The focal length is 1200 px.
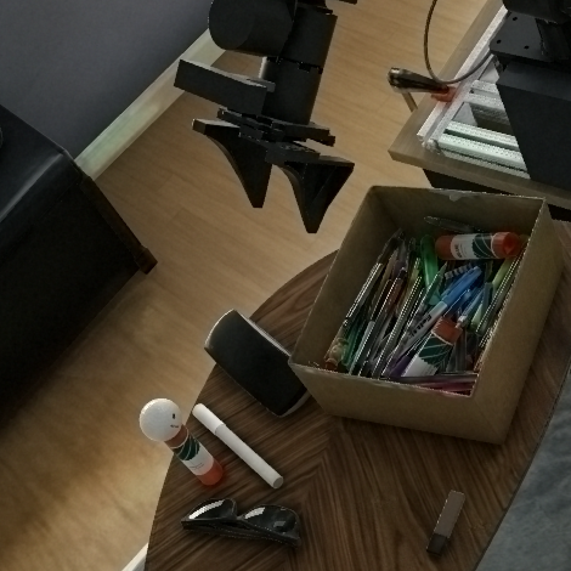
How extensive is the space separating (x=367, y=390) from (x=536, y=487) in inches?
22.59

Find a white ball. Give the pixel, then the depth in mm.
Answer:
[159,420], 1185 mm

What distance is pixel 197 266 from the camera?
283.4cm

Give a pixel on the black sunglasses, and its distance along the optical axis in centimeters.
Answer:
(281, 525), 120.1 centimeters

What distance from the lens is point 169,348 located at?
8.951ft

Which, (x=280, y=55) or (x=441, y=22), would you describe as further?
(x=441, y=22)

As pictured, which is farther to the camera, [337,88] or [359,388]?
[337,88]

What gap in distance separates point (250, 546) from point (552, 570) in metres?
0.542

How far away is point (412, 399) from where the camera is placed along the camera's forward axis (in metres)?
1.155

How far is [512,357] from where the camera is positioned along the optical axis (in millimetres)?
1170

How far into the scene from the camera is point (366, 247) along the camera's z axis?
4.279ft

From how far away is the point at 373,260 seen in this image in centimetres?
132.1

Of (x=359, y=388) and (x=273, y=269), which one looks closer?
(x=359, y=388)

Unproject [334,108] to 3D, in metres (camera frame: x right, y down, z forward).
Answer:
(0.121, -0.433, 2.944)

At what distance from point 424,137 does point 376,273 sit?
460mm

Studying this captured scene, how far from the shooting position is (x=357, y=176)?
2789 millimetres

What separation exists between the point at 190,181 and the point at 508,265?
1.848 metres

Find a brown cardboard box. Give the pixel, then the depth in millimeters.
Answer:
(410,410), 1184 millimeters

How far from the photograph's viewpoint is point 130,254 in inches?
110.88

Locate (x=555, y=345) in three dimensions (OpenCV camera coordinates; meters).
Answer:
(0.274, 0.061, 1.223)

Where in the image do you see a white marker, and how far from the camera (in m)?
(247, 457), 1.273 m
